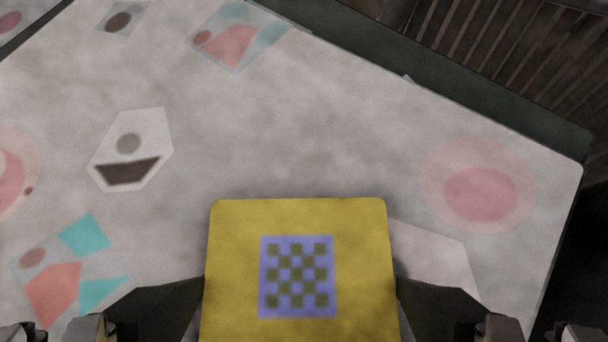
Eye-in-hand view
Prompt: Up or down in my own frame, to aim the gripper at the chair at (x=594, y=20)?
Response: up

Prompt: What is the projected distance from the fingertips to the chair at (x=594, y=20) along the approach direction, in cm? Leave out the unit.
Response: 19.1

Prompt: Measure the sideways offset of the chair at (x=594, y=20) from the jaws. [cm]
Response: 28.0 to the right

